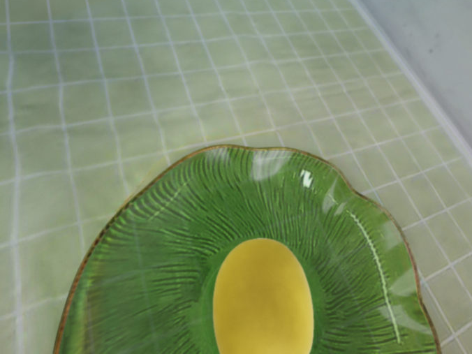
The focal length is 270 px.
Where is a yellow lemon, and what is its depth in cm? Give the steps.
Location: (269, 275)
Edges: (213, 296), (310, 296)
Size in the image = 310 - 213 = 97 px
Real size ≈ 5.8 cm
Depth = focal length * real size / size in the image = 270 * 5.8 / 97 = 16.1 cm
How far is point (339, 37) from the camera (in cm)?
36.7
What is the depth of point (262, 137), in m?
0.27
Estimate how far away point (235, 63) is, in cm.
30.3
